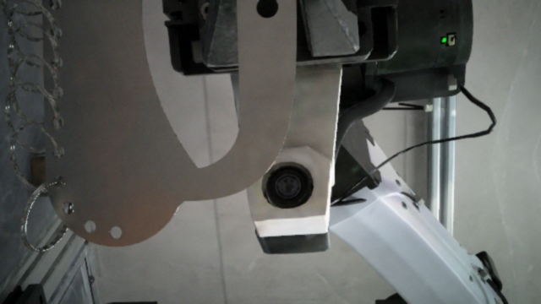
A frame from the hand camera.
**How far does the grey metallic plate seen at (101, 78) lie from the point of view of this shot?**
21.2 cm.

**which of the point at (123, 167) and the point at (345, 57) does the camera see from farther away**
The point at (345, 57).

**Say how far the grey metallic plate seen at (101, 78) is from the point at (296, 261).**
71.1 cm.

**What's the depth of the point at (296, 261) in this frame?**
89.4 cm.

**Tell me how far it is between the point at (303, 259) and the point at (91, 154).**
70.5 cm.

